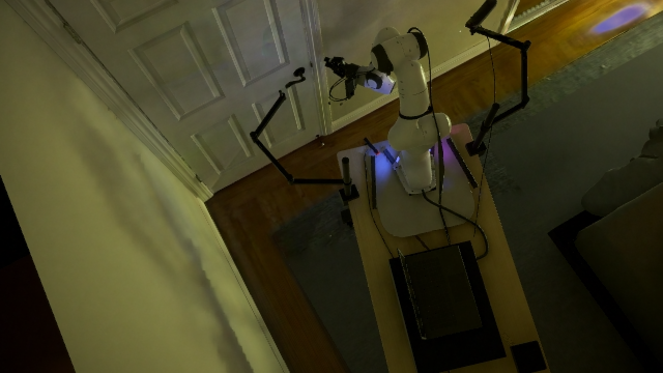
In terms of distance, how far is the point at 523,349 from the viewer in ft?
7.206

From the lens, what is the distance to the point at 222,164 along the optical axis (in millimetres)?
3217

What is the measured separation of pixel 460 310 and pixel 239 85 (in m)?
1.417

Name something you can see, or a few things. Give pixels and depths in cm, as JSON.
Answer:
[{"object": "laptop", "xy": [452, 300], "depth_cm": 221.9}]

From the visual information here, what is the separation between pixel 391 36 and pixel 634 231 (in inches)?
65.31

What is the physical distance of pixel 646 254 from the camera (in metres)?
2.722

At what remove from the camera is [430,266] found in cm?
226.7

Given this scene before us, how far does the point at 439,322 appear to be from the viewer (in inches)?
86.39

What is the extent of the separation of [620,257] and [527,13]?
185.9 centimetres

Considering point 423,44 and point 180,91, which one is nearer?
point 423,44

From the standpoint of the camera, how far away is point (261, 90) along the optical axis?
8.979 feet

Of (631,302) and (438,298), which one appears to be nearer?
(438,298)

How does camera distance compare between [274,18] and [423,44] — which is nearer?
[423,44]

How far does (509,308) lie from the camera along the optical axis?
2.296 metres

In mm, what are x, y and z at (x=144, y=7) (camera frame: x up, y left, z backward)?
(612, 641, -1884)

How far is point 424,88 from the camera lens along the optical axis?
2.035 metres

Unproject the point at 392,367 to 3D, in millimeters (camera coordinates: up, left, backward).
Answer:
(-741, -248, -2252)

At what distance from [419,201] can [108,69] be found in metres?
1.386
